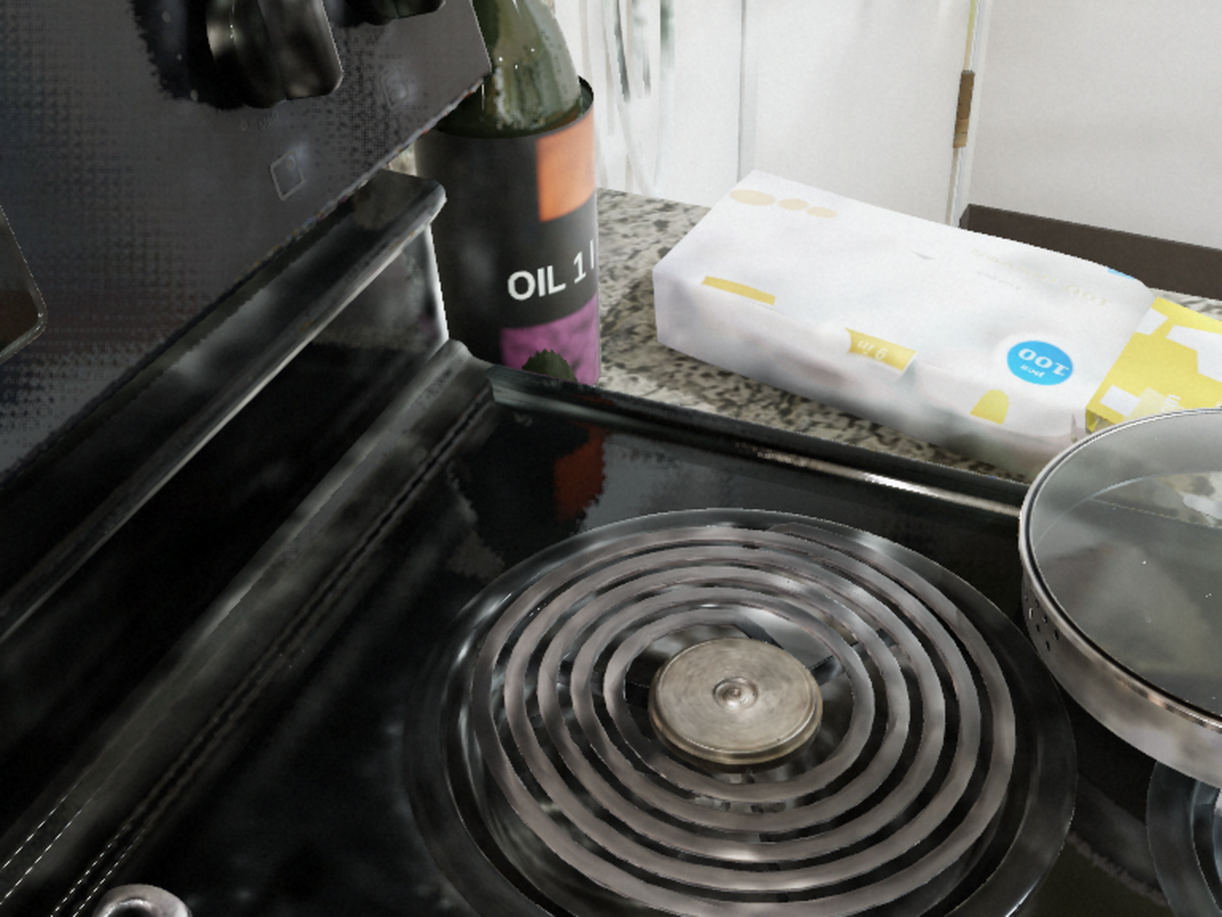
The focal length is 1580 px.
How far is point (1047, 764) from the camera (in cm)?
54.1
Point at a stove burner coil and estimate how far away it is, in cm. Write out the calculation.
Pixel: (751, 686)
Edges: (472, 719), (1014, 719)
Span in pixels = 1014 - 472 = 542 px
True span ≈ 18.7 cm
Depth = focal length * true span / span in pixels = 1580 * 18.7 / 542 = 54.5 cm
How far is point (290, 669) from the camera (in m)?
0.591
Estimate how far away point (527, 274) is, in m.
0.736
